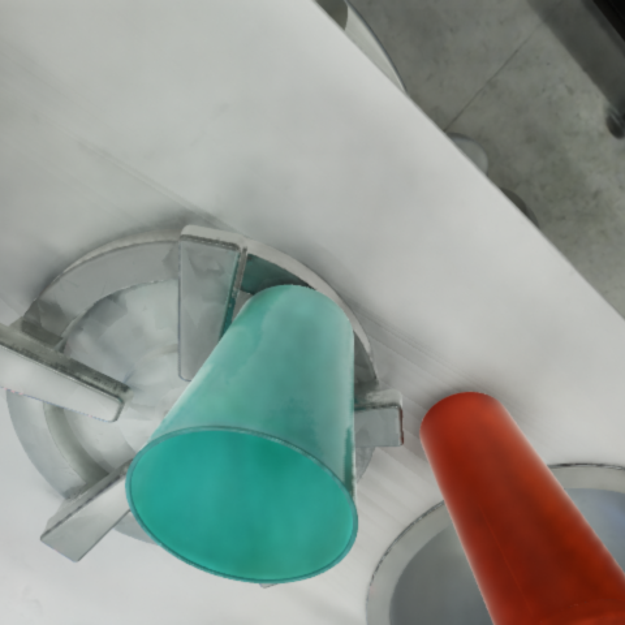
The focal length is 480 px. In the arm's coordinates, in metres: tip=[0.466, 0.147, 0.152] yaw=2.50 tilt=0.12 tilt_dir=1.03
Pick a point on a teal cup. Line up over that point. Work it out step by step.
Teal cup: at (245, 426)
Spot straight below the gripper: (316, 329)
Offset right in the image ≈ -0.012 m
Offset up in the image ≈ 0.011 m, ignoring height (the point only appears below the landing spot because of the viewpoint)
Image right, in the arm's axes = (cos(yaw), sin(yaw)) = (cos(2.50), sin(2.50)) = (-0.801, 0.598)
Image up, in the arm's axes = (-sin(yaw), cos(yaw)) = (-0.598, -0.801)
Move = offset right × image right + offset up × image up = -0.012 × (-0.801, 0.598) + 0.011 × (-0.598, -0.801) = (0.003, -0.016) m
Target = tip + move = (0.466, 0.147) + (0.003, -0.016) = (0.469, 0.131) m
Length of the move = √(0.003² + (-0.016)²) = 0.016 m
Lined up to begin with (within 0.02 m)? 0.016 < 0.02, so yes
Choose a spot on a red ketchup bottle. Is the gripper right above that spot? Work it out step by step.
Red ketchup bottle: at (492, 508)
Spot straight below the gripper: (316, 329)
Offset right in the image ≈ 0.050 m
Offset up in the image ≈ -0.038 m
Image right, in the arm's axes = (cos(yaw), sin(yaw)) = (cos(2.50), sin(2.50)) = (-0.801, 0.598)
Image up, in the arm's axes = (-sin(yaw), cos(yaw)) = (-0.598, -0.801)
Move = offset right × image right + offset up × image up = 0.050 × (-0.801, 0.598) + (-0.038) × (-0.598, -0.801) = (-0.017, 0.060) m
Target = tip + move = (0.466, 0.147) + (-0.017, 0.060) = (0.449, 0.207) m
Length of the move = √((-0.017)² + 0.060²) = 0.062 m
Lined up (within 0.02 m)? 0.062 ≥ 0.02, so no
